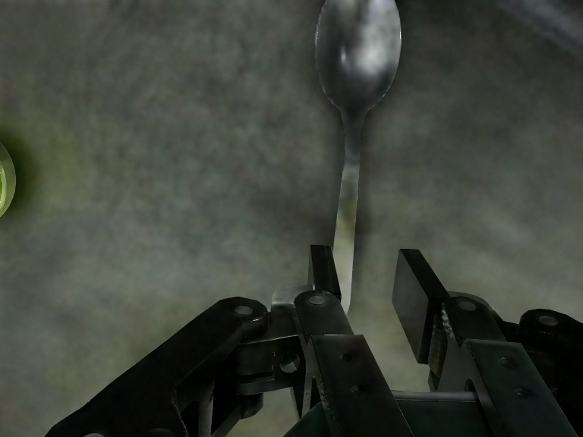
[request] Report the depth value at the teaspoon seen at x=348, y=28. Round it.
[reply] about 18 cm
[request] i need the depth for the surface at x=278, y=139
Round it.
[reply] about 19 cm
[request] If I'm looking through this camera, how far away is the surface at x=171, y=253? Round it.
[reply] about 19 cm
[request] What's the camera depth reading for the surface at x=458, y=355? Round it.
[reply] about 11 cm
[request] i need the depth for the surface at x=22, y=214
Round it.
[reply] about 19 cm
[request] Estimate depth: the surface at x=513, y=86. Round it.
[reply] about 19 cm
